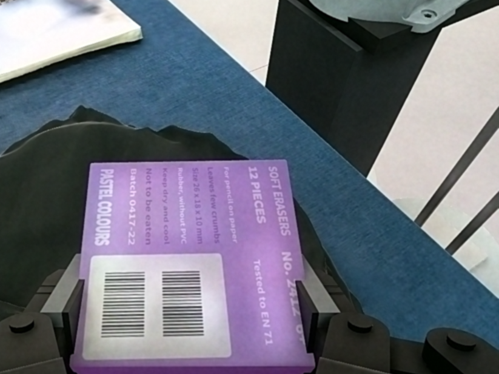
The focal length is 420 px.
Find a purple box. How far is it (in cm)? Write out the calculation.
Position in the image: (229, 293)
Edge pixels: (83, 286), (295, 283)
Size in the image = sqrt((295 - 83)^2 + (286 - 283)^2) = 212 px
Actual size ≈ 5.6 cm
Distance = focal length * actual size / size in the image = 420 * 5.6 / 212 = 11.1 cm
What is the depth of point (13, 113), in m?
0.41
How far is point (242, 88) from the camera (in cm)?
42.3
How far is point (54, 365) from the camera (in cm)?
7.1
